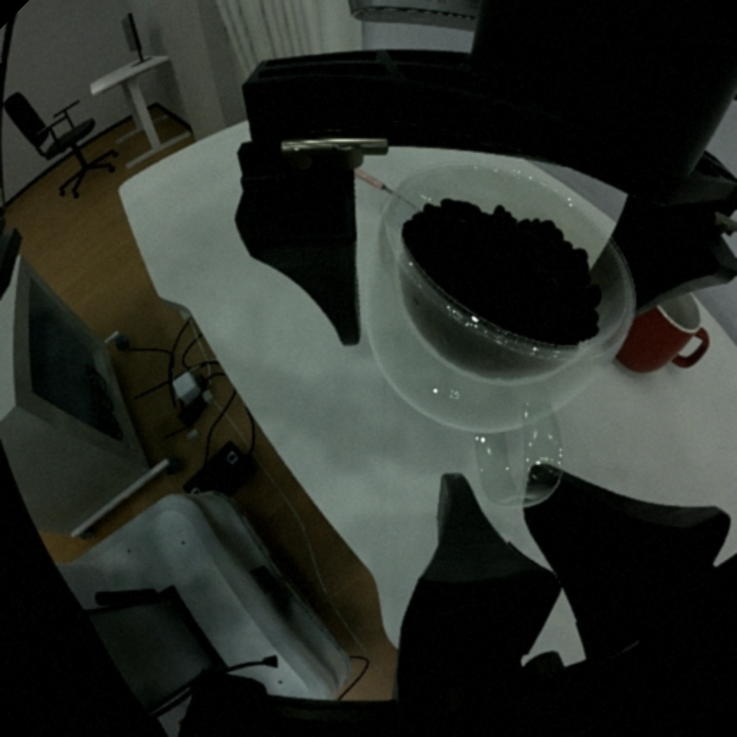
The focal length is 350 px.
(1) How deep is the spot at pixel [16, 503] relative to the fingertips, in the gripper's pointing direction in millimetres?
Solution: 56 mm
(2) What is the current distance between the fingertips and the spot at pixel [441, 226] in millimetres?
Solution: 93 mm
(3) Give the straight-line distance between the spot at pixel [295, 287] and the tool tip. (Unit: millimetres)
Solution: 292 mm
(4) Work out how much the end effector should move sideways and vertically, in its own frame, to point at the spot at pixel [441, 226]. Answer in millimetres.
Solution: left: 18 mm / up: 90 mm
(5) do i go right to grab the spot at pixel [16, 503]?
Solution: no
